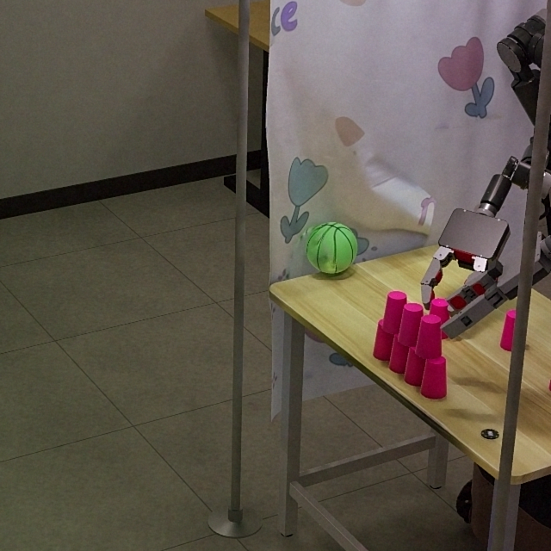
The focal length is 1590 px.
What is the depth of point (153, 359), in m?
5.13
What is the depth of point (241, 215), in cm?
391.6
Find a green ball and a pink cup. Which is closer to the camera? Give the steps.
Green ball: at (333, 251), depth ≈ 397.3 cm
Pink cup: at (436, 384), depth ≈ 349.0 cm
Depths: 349.0 < 397.3
Closer to the camera: pink cup
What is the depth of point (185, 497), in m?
4.44
